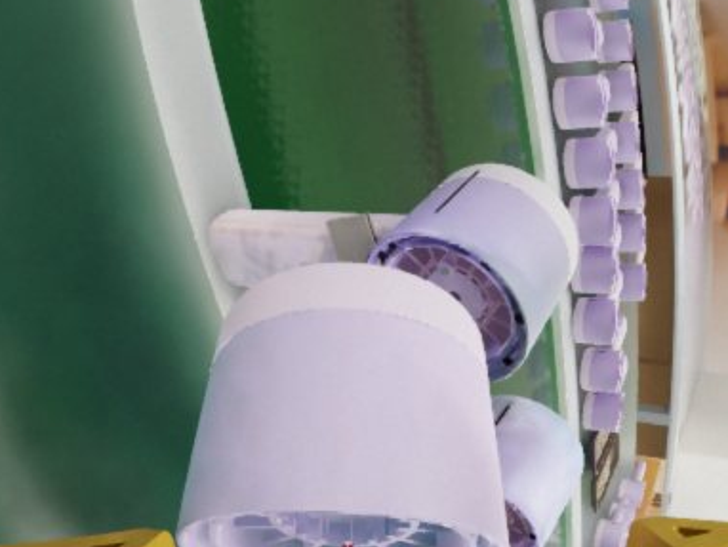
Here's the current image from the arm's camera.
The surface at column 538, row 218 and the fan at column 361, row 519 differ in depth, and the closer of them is the fan at column 361, row 519.
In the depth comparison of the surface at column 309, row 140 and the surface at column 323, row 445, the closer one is the surface at column 323, row 445.
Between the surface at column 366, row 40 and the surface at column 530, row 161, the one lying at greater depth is the surface at column 530, row 161.
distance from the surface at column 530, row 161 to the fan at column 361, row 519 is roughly 0.566 m
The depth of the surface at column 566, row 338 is 0.727 m.
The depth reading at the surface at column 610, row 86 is 0.743 m.
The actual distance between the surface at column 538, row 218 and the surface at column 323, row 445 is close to 0.127 m.
